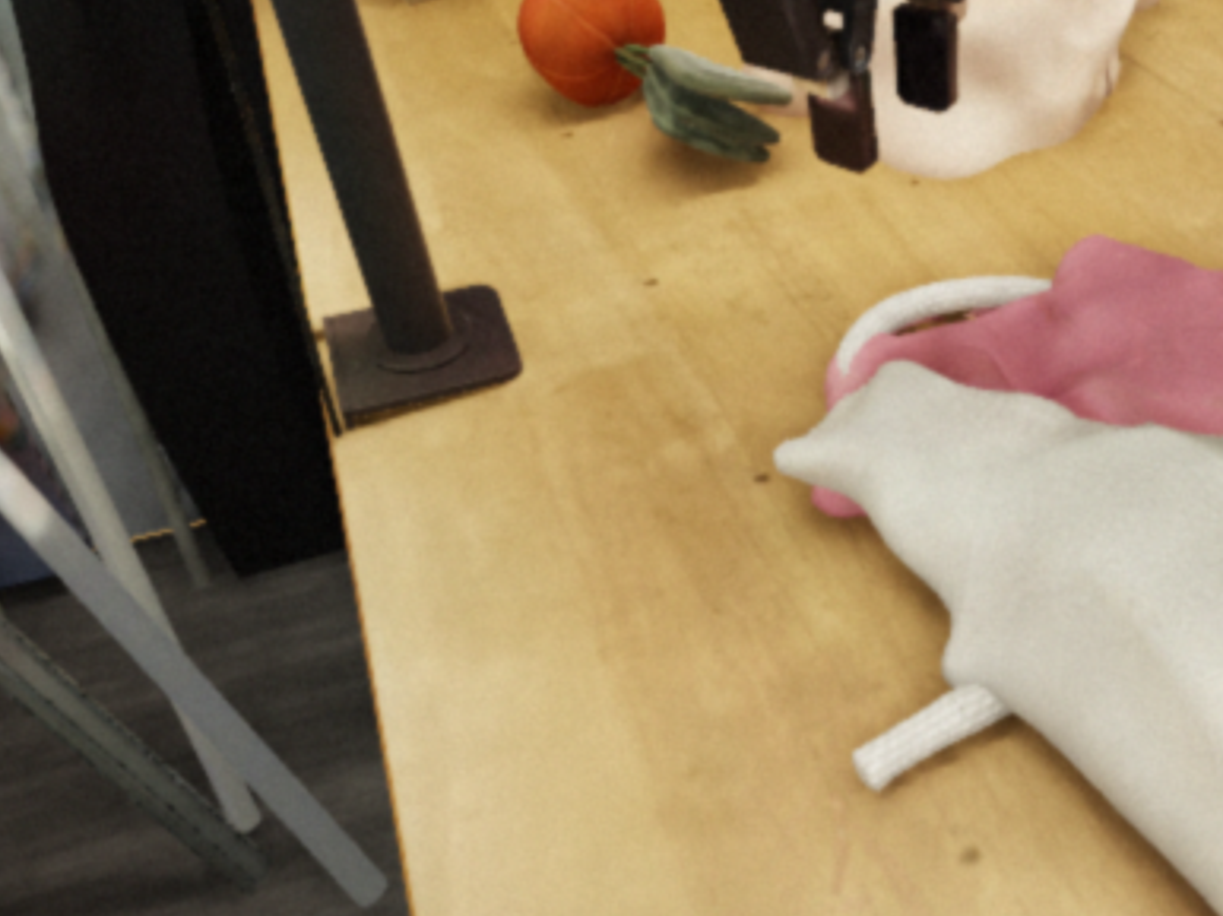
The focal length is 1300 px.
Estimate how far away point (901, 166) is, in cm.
64.4
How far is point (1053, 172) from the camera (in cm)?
63.0
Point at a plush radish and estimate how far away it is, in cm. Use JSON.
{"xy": [590, 61], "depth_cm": 69.8}
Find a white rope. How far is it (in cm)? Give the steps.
Location: (936, 724)
Edges: (856, 773), (991, 695)
Size in pixels = sqrt((991 - 856)**2 + (773 - 695)**2) = 156 px
Real size ~ 4.6 cm
Distance = focal length * real size / size in pixels = 1300 * 4.6 / 156 = 38.3 cm
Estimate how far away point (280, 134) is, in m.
0.74
